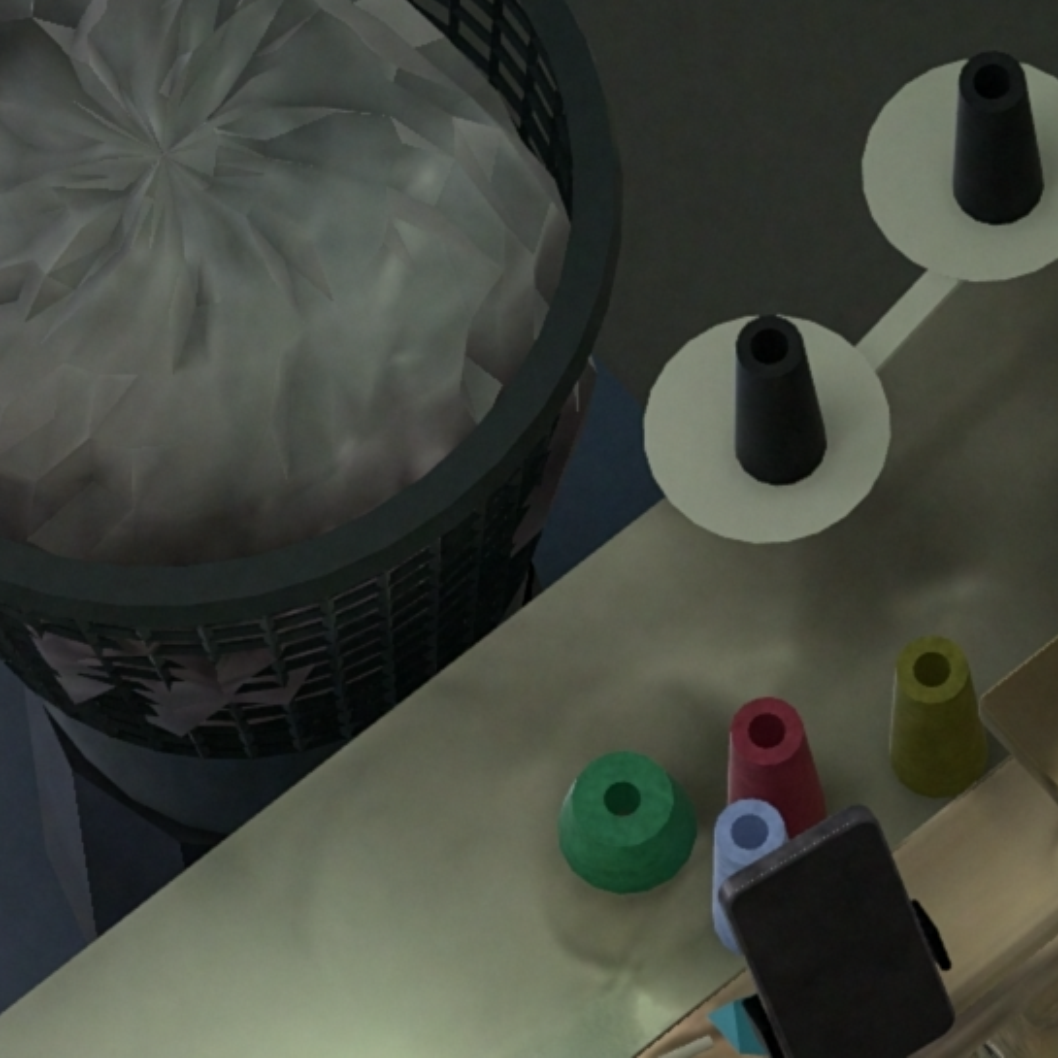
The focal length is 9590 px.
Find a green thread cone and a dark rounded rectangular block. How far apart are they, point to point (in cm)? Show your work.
Green thread cone: pixel (647, 857), depth: about 457.1 cm
Dark rounded rectangular block: pixel (837, 923), depth: about 423.4 cm
Difference across the image: about 8.4 cm
Depth difference = 457.1 - 423.4 = 33.7 cm
Straight-line distance = sqrt(difference across the image^2 + depth difference^2) = sqrt(8.4^2 + 33.7^2) = 34.7 cm
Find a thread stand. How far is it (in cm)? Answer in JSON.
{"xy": [936, 220], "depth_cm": 452.5}
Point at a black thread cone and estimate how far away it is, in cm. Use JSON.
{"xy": [985, 162], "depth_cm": 446.4}
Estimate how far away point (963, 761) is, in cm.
457.4
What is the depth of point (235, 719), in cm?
481.0
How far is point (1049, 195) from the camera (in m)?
4.527
